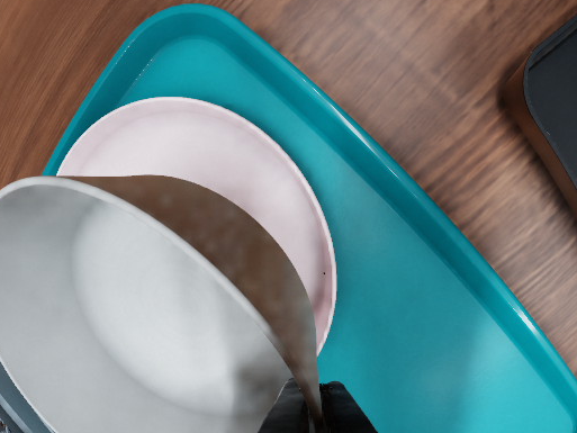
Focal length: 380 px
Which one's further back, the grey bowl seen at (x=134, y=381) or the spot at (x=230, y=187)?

spot at (x=230, y=187)

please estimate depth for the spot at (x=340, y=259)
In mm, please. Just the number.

197

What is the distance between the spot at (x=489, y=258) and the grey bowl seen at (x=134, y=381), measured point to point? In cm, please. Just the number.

18.6

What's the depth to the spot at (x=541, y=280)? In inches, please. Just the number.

7.1

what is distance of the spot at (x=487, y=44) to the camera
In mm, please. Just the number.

167

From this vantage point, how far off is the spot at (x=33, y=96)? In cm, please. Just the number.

23.0

